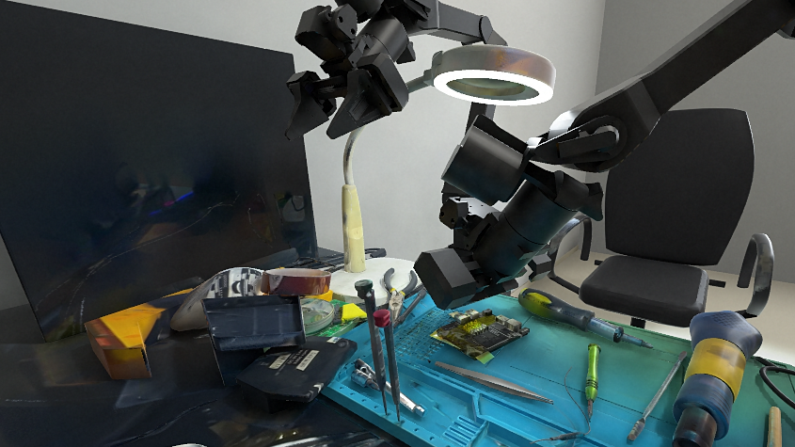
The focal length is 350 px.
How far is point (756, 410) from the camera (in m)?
0.304
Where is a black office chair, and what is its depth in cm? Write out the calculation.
Pixel: (708, 155)
Edge pixels: (600, 308), (750, 129)
Size in pixels = sqrt((750 - 600)^2 + (308 - 129)^2) = 234 px
Real size ≈ 80.7 cm
Depth = focal length * real size / size in pixels = 350 * 80.7 / 234 = 120.7 cm
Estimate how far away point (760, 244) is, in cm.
100.2
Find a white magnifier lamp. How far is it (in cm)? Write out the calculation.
Pixel: (458, 69)
Edge pixels: (431, 66), (554, 82)
Size in pixels = sqrt((554 - 431)^2 + (82 - 66)^2) = 124 px
Real size ≈ 12.8 cm
Depth = focal length * real size / size in pixels = 350 * 12.8 / 124 = 36.1 cm
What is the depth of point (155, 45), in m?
0.470
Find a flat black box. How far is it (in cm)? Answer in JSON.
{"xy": [300, 363], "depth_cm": 34.2}
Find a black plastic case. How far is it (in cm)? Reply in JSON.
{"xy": [248, 318], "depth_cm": 39.4}
